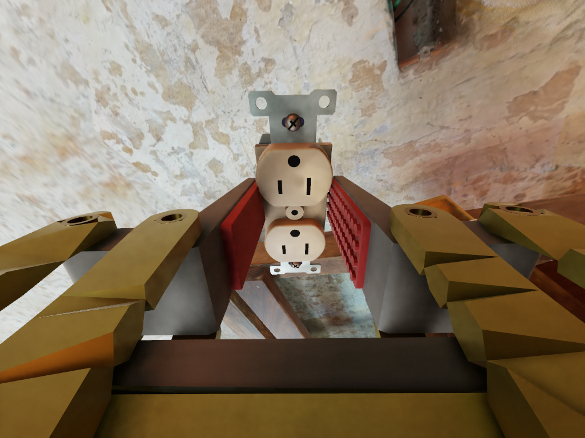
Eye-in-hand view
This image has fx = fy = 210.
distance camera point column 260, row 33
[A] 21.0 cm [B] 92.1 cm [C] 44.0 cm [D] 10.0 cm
[A] 21.0 cm
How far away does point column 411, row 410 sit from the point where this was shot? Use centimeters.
1.6 cm.
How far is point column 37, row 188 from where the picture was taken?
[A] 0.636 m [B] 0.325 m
[B] 0.325 m
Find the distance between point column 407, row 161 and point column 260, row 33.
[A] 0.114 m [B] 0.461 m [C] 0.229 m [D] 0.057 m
[C] 0.229 m
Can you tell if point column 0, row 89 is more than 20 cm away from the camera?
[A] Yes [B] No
[A] Yes
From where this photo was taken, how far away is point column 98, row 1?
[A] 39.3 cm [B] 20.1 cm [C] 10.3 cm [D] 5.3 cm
[B] 20.1 cm
